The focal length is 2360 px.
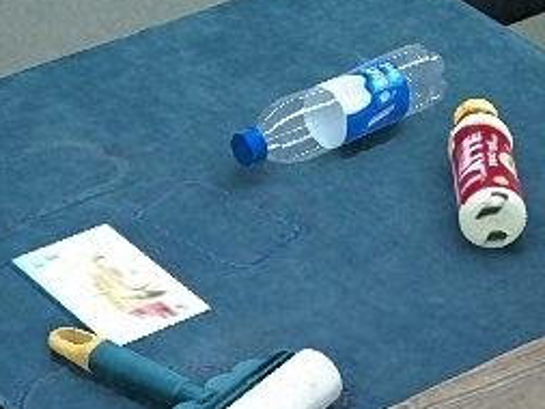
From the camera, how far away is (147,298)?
74.70 inches

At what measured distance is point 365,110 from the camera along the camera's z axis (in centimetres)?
207.4

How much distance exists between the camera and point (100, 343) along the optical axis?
1807mm

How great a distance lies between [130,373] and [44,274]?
0.564 feet

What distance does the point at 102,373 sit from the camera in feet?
5.901

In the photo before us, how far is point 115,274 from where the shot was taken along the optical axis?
1.922 metres

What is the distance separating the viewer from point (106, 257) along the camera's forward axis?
1.942 metres

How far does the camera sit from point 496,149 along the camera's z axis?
200.8cm

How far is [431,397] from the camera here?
1.804 meters

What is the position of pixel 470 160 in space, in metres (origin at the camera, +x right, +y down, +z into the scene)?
(0.168, -0.037, 2.000)

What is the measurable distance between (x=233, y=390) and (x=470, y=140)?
377 millimetres

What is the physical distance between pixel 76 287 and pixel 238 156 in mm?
216

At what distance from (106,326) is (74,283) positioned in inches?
2.50

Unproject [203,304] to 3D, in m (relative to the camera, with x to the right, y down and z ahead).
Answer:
(-0.055, 0.081, 1.894)
